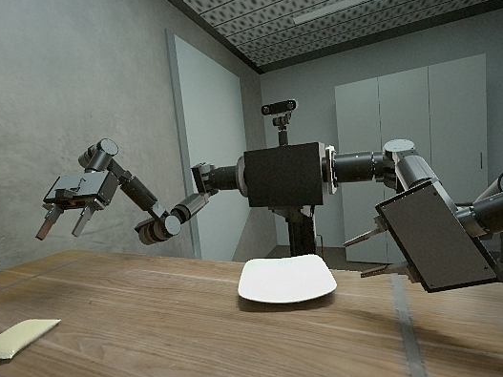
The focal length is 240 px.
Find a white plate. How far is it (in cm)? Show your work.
Position in the image: (277, 281)
Opposite edges: (238, 283), (332, 276)
Size in pixels = sqrt((332 - 238)**2 + (283 - 276)**2) = 94 px
True size ~ 21.4 cm
Depth = focal length * true size / size in pixels = 240 * 21.4 / 94 = 54.6 cm
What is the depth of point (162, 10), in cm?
167.5
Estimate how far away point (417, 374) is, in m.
0.296
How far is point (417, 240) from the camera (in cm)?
34.1
